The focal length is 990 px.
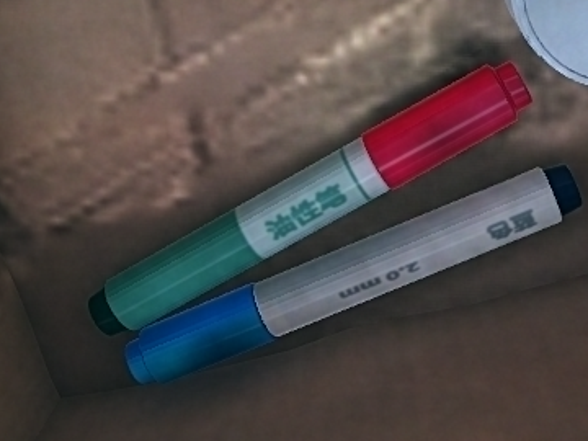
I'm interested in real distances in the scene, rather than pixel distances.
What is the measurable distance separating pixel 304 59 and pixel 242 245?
0.055m

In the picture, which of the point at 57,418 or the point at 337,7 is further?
the point at 57,418

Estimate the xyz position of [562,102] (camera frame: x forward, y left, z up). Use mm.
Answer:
(275, -77, 34)

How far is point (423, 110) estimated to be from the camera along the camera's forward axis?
26.5 centimetres

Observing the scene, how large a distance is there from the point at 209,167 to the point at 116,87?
34mm

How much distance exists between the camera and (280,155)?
0.286 metres

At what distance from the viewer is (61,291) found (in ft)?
0.991

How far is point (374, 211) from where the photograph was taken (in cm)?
28.9

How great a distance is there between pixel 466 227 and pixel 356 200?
3.1 cm

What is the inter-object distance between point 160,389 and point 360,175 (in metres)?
0.092

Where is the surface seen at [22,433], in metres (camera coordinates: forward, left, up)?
(0.283, 0.074, -0.059)

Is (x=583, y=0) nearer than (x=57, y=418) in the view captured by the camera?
Yes

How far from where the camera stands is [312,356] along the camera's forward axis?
0.291 m

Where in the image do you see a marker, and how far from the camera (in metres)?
(484, 222), 0.270 metres

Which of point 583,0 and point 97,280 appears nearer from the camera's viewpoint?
point 583,0

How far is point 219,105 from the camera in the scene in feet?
0.926

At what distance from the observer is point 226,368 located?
0.998ft

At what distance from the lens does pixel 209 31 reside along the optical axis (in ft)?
0.907
